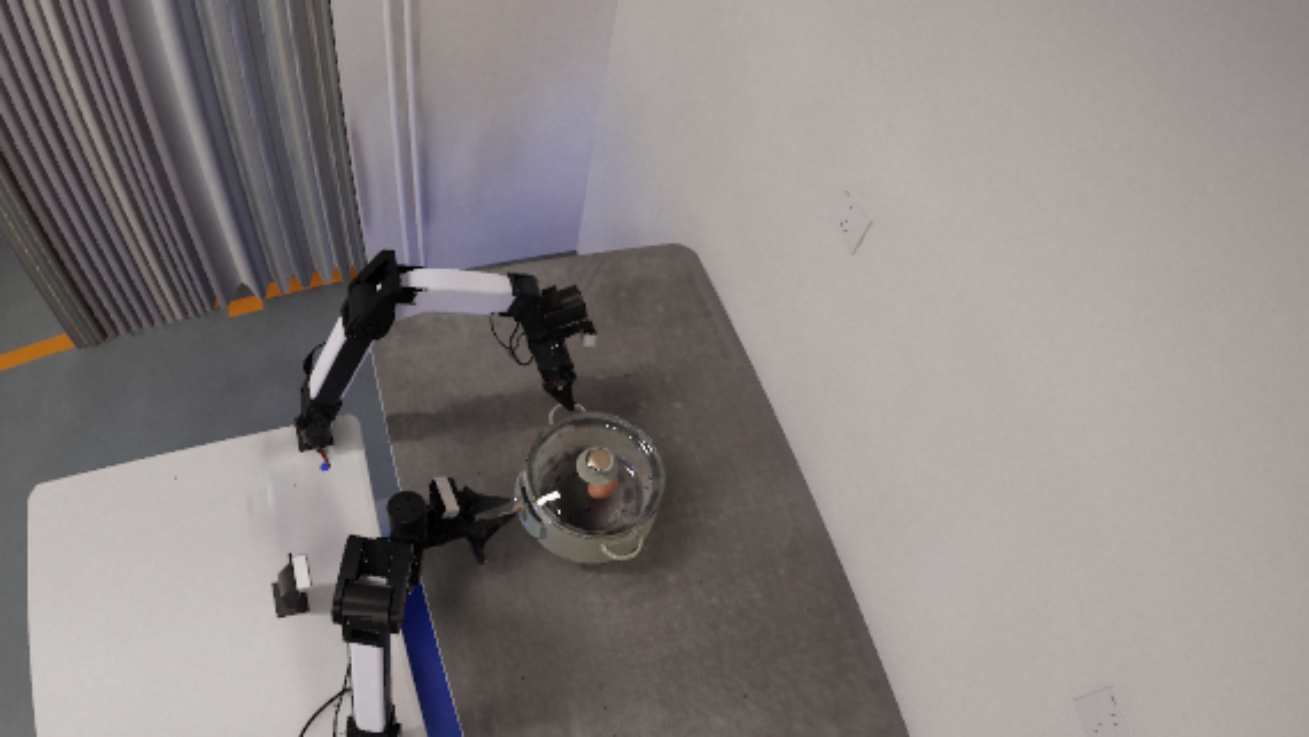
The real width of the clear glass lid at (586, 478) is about 0.23 m.
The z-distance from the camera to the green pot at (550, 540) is 1.28 m.
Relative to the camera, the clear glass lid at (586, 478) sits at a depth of 1.24 m.
